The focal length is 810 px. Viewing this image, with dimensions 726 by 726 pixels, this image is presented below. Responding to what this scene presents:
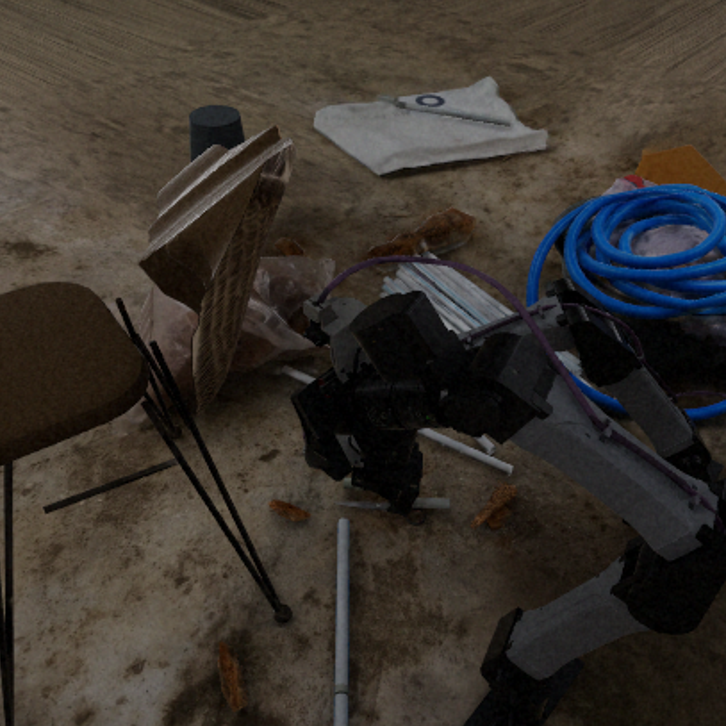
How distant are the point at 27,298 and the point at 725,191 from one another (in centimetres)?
170.2

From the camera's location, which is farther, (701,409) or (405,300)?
(701,409)

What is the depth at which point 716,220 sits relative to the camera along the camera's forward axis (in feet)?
4.533

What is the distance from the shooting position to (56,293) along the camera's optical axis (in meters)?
0.969

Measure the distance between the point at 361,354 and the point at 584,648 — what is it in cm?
38.4

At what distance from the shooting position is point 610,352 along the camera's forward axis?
3.296 feet

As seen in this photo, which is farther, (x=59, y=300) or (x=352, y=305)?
(x=59, y=300)

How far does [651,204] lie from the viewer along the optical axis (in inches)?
58.24

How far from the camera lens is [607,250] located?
1.381 m

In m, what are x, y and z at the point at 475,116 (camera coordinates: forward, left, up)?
(2.288, -0.317, 0.693)

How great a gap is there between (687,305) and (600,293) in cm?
13.9

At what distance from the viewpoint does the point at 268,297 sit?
146.2 cm

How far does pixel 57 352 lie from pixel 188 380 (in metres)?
0.475

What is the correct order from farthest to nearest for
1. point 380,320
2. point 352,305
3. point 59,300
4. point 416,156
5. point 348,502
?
1. point 416,156
2. point 348,502
3. point 59,300
4. point 352,305
5. point 380,320

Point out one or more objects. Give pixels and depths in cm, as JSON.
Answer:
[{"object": "white sack", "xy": [414, 145], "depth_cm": 217.6}, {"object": "brown chair", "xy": [91, 370], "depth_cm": 86.5}]

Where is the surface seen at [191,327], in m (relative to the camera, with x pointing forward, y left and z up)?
(1.367, 0.288, 0.060)

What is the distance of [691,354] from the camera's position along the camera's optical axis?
4.696 feet

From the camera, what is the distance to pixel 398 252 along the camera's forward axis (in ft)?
5.667
